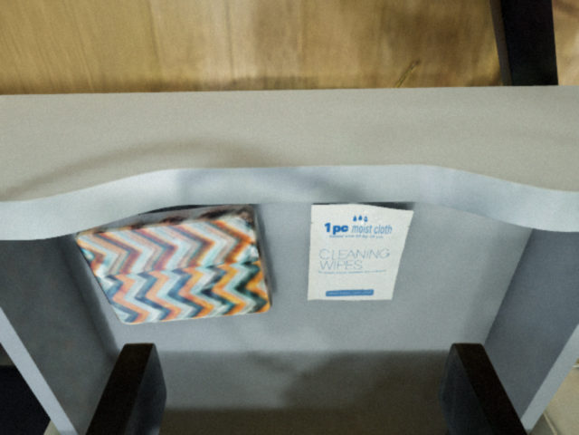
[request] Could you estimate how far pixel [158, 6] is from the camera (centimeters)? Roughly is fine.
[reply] 73 centimetres
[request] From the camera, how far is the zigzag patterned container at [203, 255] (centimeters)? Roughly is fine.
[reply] 25 centimetres
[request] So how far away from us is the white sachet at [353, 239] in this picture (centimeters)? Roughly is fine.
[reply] 25 centimetres
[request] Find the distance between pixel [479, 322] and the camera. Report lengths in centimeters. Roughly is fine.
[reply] 31 centimetres
